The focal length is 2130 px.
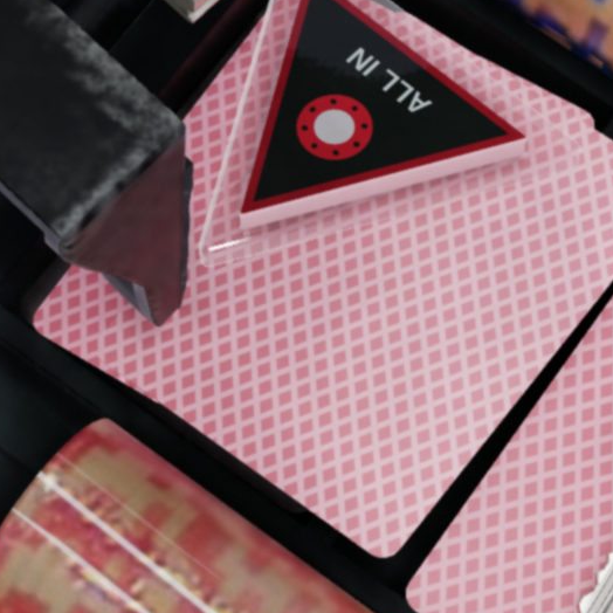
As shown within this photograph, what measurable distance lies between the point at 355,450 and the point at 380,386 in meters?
0.01

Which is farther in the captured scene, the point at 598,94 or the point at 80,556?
the point at 598,94

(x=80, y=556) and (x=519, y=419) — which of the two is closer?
(x=80, y=556)

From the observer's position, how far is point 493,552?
35.1cm

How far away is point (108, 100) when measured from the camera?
265 mm

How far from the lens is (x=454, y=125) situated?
37.2 centimetres

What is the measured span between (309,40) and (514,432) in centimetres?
7.8

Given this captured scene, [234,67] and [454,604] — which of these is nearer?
[454,604]

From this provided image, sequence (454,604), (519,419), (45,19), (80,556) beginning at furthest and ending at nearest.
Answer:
(519,419)
(454,604)
(80,556)
(45,19)

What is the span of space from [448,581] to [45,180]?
121mm

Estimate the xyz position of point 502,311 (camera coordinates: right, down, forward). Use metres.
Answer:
(0.033, 0.001, 0.362)

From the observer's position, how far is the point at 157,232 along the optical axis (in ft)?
0.95

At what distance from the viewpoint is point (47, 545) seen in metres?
0.33

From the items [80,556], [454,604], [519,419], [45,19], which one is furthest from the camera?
[519,419]

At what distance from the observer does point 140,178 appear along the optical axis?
26.5 centimetres

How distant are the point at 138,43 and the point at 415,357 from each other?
0.08m

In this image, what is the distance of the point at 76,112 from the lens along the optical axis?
26.4cm

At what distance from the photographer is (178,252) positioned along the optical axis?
0.31 meters

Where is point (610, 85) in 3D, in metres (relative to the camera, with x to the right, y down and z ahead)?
(0.054, -0.039, 0.381)

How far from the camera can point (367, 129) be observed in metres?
0.37

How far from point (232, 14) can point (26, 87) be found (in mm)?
127

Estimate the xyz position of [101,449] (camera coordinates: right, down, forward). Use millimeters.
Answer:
(-32, 23, 337)

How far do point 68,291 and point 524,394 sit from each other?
0.269ft
